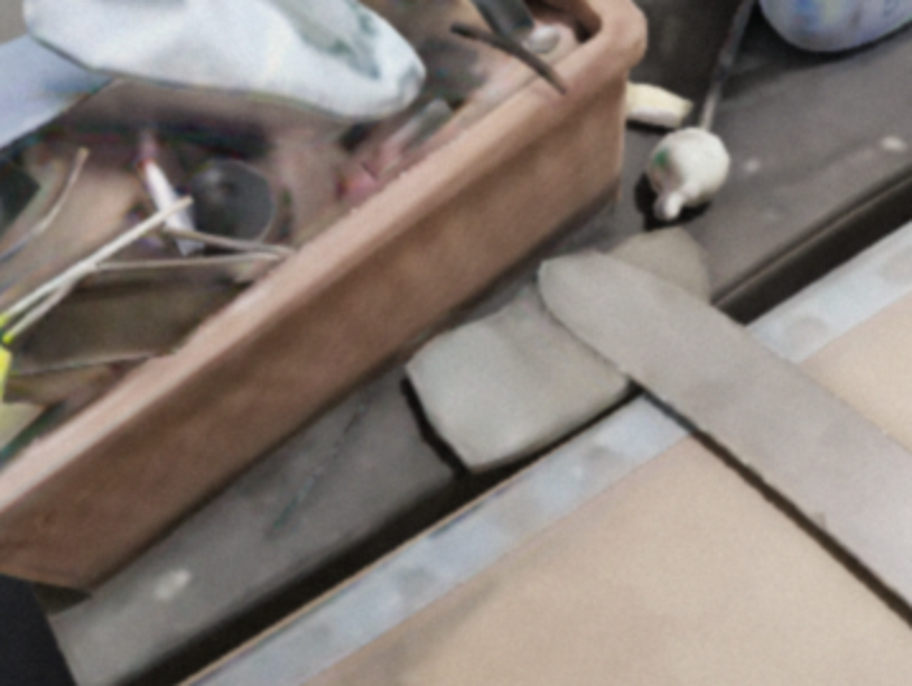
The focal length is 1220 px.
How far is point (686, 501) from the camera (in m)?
0.398
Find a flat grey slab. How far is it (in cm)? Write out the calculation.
Location: (492, 371)
Edges: (433, 428), (575, 339)
Apparent size = √((575 - 433)² + (428 - 339)²) = 168 px
True size ≈ 5.8 cm
Depth = focal length · true size / apparent size = 1220 · 5.8 / 168 = 42.1 cm
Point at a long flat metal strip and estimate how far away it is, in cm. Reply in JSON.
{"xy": [811, 460], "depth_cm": 38.6}
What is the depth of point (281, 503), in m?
0.442
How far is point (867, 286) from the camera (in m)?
0.409
